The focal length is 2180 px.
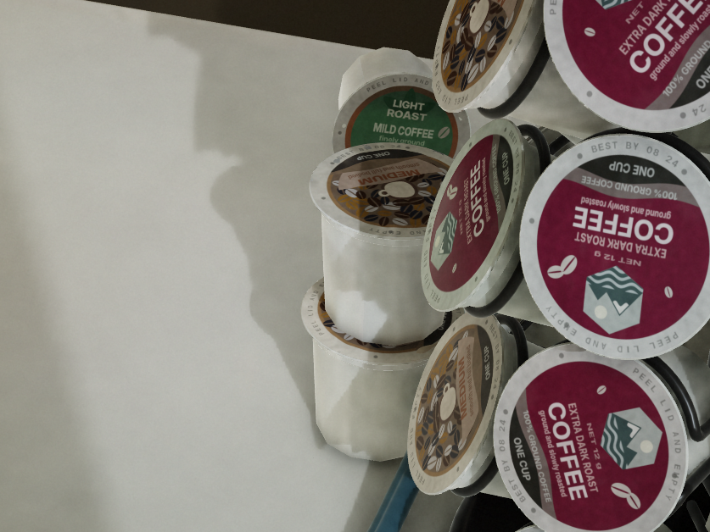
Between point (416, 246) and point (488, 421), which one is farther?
point (416, 246)

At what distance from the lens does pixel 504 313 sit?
537mm

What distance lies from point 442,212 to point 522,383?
5.4 centimetres

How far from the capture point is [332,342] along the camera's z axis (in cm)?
65.4

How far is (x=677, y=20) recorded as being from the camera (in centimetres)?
44.1

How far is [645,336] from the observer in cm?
47.9

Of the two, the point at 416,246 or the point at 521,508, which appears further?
the point at 416,246

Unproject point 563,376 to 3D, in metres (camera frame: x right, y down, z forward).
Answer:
(0.049, 0.026, 0.515)

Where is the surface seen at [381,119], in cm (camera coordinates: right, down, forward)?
(0.9, -5.3, 78.0)

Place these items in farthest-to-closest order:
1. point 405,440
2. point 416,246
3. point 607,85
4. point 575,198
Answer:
point 405,440, point 416,246, point 575,198, point 607,85

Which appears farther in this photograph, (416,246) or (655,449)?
(416,246)

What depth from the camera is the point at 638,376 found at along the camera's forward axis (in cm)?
50.6

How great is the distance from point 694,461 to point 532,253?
72 mm

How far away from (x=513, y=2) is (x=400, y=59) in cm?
31.6

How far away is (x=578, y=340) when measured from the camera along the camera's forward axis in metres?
0.487

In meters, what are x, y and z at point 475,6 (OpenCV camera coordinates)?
(0.028, -0.060, 0.506)

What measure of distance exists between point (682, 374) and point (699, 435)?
0.023 meters

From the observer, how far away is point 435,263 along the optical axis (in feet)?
1.785

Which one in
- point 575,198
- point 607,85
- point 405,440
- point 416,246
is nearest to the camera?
point 607,85

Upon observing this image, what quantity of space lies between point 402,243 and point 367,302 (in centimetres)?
2.7

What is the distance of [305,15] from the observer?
266.1 cm

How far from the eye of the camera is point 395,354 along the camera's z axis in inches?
25.64

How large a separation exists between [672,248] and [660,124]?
0.037 m
